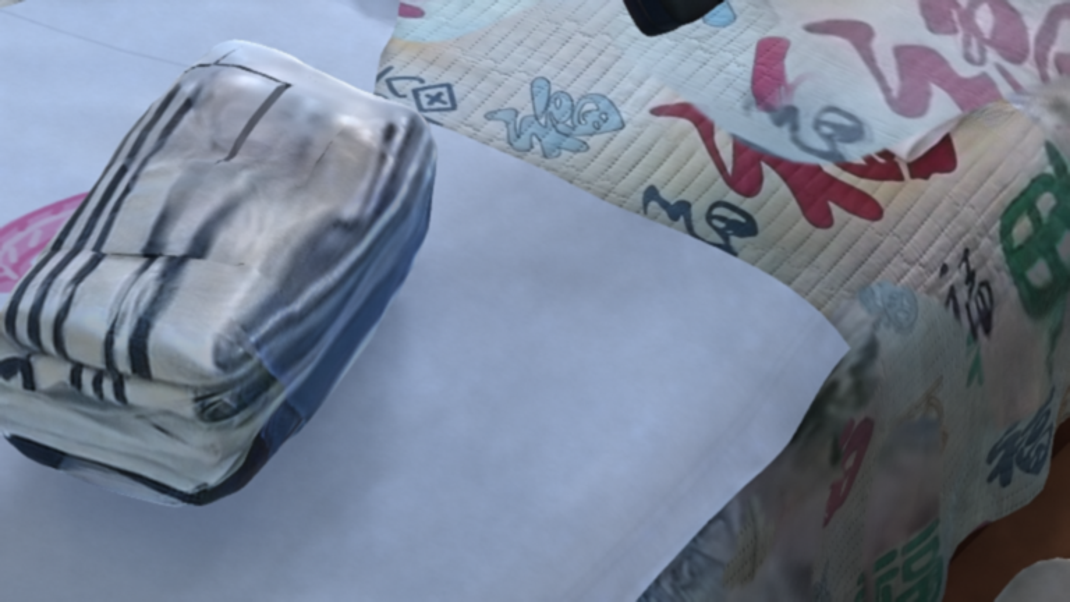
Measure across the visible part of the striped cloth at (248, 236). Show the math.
Physical size ≈ 27.3 cm
Edge pixels: (73, 476), (356, 89)
Size in the image = √((356 - 73)² + (476 - 89)²) = 479 px
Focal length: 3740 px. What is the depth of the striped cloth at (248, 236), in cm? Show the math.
Depth = focal length · physical size / size in the image = 3740 · 27.3 / 479 = 213.2 cm
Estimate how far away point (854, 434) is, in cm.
220.8
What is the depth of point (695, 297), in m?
2.18
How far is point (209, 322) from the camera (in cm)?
193.5
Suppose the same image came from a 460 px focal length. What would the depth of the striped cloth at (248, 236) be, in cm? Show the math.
Depth = focal length · physical size / size in the image = 460 · 27.3 / 479 = 26.2 cm
